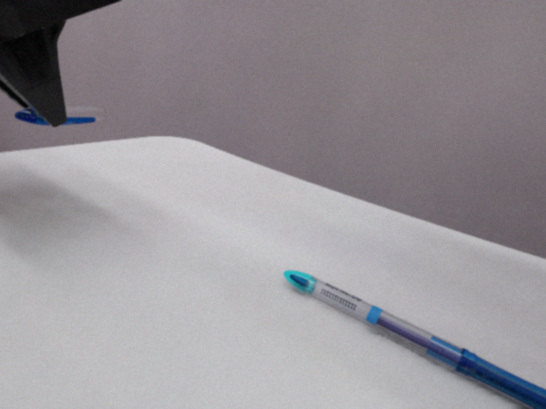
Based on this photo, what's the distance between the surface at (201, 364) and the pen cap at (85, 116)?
21.3 centimeters
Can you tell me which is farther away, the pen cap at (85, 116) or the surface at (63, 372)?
the pen cap at (85, 116)
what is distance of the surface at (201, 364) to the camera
13.2 centimeters
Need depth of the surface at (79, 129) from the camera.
126.7 centimeters
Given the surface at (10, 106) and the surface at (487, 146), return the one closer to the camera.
the surface at (487, 146)
